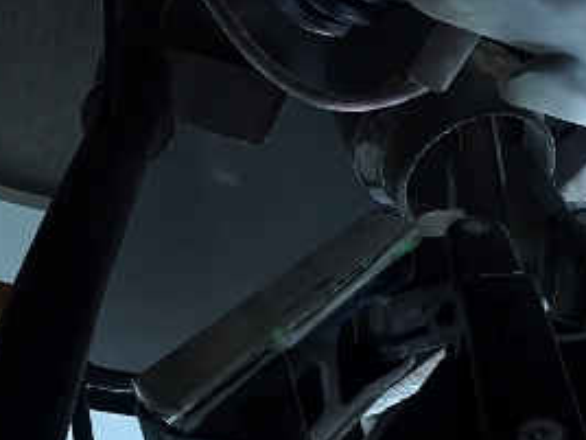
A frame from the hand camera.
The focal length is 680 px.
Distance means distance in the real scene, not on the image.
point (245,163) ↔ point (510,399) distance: 18 centimeters
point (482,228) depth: 12 centimeters
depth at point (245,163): 25 centimeters
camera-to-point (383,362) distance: 13 centimeters
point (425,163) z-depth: 23 centimeters
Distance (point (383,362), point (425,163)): 12 centimeters
